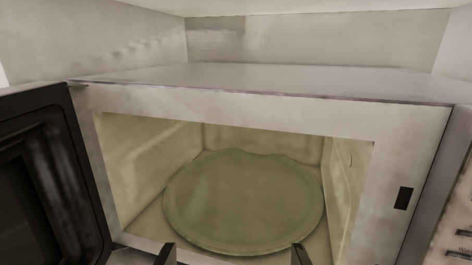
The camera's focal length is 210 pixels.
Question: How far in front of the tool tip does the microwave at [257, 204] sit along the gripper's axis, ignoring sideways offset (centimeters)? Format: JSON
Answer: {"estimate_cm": 21.2}

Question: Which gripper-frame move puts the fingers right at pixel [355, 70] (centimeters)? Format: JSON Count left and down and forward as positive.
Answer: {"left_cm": -20.7, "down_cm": -16.5, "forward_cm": 23.5}

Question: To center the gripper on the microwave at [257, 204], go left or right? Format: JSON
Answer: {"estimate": "right"}

